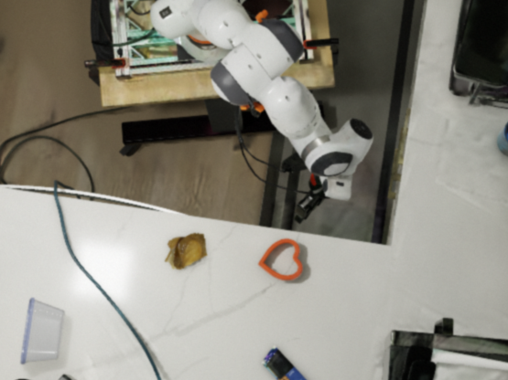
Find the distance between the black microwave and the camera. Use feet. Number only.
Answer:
10.4
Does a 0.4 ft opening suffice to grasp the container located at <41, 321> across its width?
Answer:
Yes.
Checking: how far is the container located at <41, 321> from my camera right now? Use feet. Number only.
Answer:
11.1
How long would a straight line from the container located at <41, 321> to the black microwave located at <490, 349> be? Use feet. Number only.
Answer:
3.4
